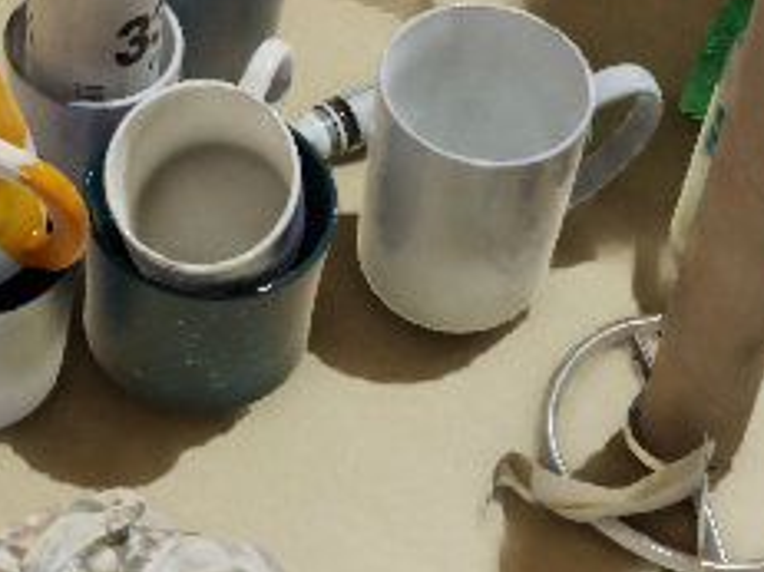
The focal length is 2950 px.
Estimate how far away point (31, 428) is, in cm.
123.5
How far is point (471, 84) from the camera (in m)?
1.267
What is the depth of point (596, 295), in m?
1.290
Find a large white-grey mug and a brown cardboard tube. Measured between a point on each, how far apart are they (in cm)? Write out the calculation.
Large white-grey mug: pixel (481, 94), depth ≈ 127.0 cm
Brown cardboard tube: pixel (735, 272), depth ≈ 112.1 cm
Gap across the image ≈ 10.2 cm
Depth gap = 127.0 - 112.1 = 14.9 cm
Straight-line distance = √(gap across the image² + depth gap²) = √(10.2² + 14.9²) = 18.1 cm
